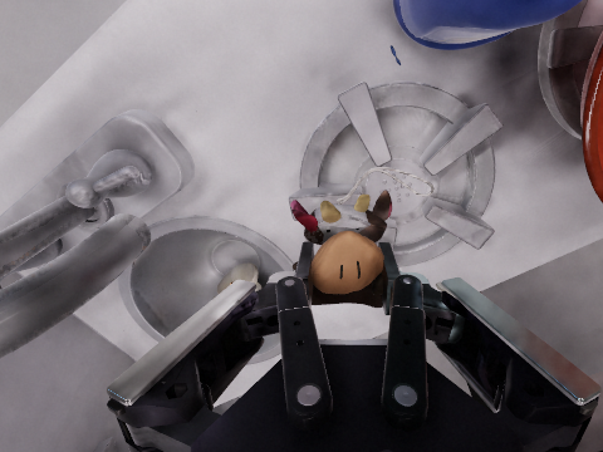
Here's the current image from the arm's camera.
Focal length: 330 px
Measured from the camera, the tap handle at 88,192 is 18.2 cm away.
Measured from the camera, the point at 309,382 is 8.8 cm away.
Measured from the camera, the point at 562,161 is 20.1 cm away.
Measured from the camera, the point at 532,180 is 21.0 cm away.
